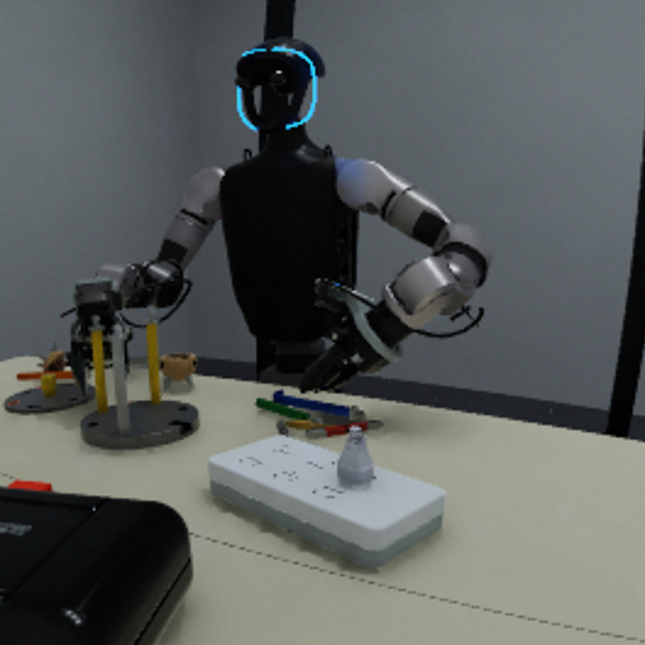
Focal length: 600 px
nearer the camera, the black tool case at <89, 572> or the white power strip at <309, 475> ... The black tool case.
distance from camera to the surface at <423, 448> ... 582mm.
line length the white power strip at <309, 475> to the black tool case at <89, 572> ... 220mm.
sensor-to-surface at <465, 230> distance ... 760mm.
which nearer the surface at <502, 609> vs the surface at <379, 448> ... The surface at <502, 609>.
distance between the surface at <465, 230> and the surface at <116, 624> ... 650mm.
